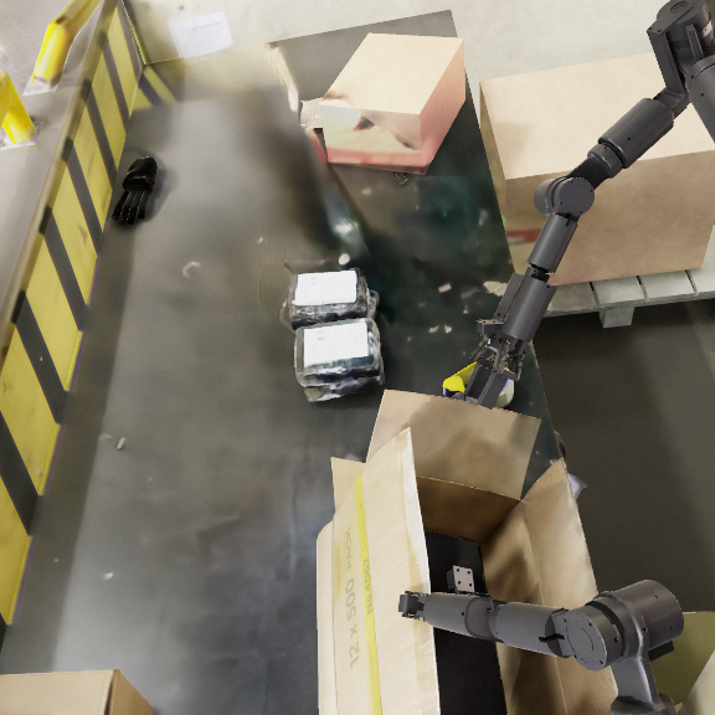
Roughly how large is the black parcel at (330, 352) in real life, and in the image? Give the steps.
Actual size ≈ 19.0 cm
Opposite edges: (294, 357), (379, 346)
Size in pixels = √((379 − 294)² + (357 − 346)²) = 86 px
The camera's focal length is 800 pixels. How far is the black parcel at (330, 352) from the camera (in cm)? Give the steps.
Distance = focal length × actual size ÷ size in pixels = 800 × 19.0 ÷ 86 = 176.7 cm
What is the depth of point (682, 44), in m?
1.172
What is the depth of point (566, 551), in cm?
119.6
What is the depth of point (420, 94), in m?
2.183
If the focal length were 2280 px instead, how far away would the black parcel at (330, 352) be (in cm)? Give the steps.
Distance = focal length × actual size ÷ size in pixels = 2280 × 19.0 ÷ 86 = 503.7 cm
